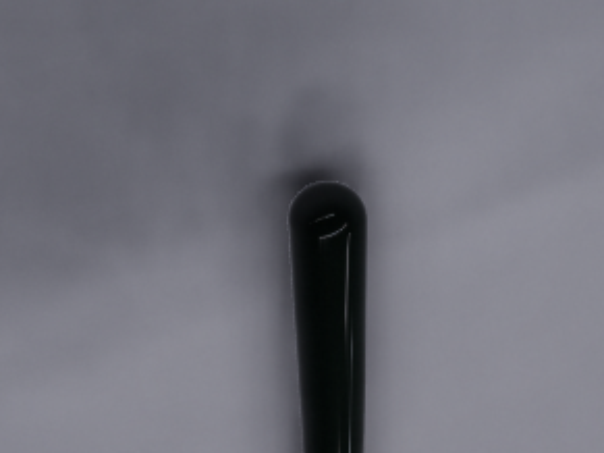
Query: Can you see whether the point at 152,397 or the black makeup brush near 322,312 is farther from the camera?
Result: point at 152,397
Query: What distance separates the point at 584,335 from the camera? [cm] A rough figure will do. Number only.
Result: 17
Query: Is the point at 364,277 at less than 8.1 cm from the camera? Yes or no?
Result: No
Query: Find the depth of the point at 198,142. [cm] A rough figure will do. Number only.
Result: 14
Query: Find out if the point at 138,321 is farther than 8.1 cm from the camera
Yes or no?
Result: Yes
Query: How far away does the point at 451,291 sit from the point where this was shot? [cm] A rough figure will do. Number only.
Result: 16
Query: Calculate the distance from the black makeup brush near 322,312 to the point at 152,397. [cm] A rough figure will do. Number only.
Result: 7
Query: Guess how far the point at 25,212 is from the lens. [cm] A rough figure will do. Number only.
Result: 15
